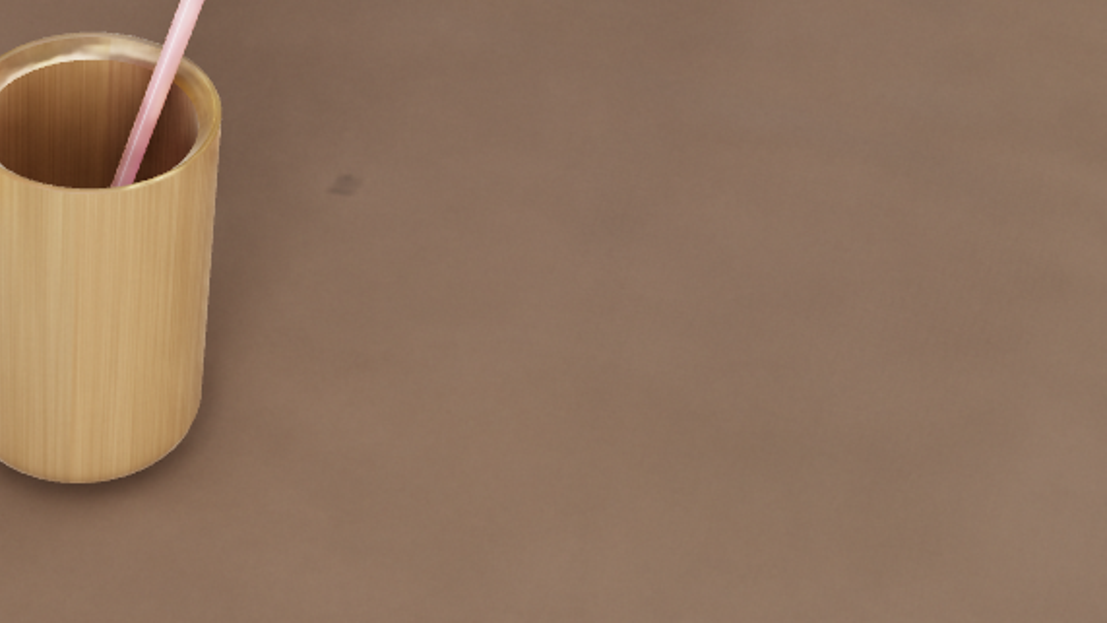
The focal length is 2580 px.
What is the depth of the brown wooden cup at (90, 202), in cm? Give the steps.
True size ≈ 14.9 cm
Edge pixels: (90, 32), (90, 482)
Size in pixels = 482 - 32 = 450 px
Depth = focal length × true size / size in pixels = 2580 × 14.9 / 450 = 85.4 cm
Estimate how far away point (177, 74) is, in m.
0.834
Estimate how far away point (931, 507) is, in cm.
90.0
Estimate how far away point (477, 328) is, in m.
0.945
